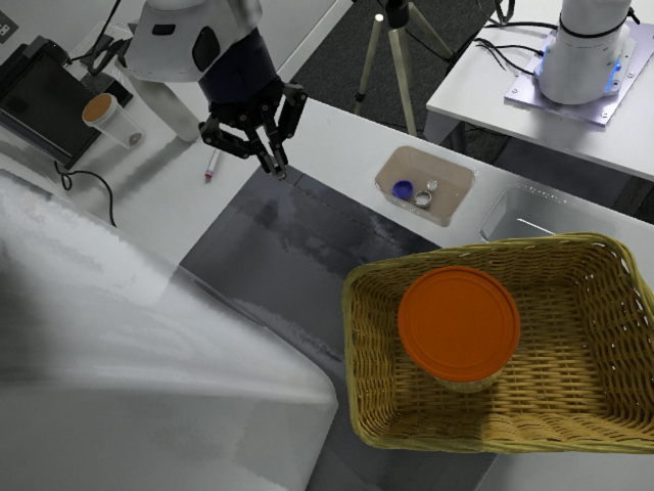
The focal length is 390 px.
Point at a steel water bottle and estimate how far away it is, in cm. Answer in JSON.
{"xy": [164, 97], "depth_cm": 91.9}
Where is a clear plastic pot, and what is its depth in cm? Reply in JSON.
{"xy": [107, 109], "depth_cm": 100.0}
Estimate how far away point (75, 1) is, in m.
1.453
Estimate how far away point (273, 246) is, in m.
0.494
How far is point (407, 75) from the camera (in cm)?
129.3
